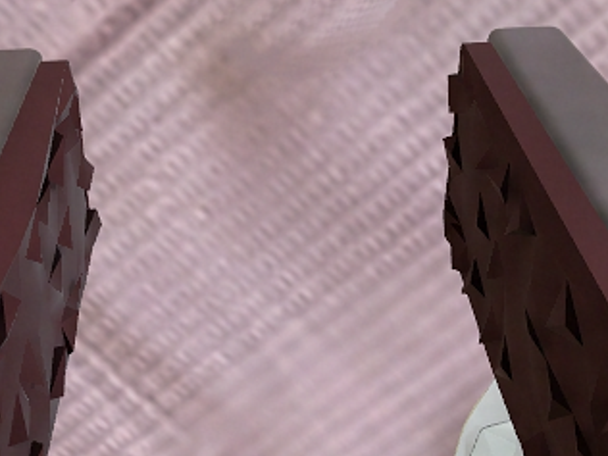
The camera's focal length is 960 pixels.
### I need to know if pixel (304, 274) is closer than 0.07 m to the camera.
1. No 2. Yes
1. No

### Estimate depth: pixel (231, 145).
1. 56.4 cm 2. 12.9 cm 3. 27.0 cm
2. 12.9 cm

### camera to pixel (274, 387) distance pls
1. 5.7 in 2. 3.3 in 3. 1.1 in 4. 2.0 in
1. 5.7 in

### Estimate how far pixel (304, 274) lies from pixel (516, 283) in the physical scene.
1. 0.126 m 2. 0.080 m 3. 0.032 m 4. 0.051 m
2. 0.080 m

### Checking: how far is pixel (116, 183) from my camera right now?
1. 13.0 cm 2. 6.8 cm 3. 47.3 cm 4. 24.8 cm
1. 13.0 cm

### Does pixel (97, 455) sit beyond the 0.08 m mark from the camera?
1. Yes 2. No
1. Yes

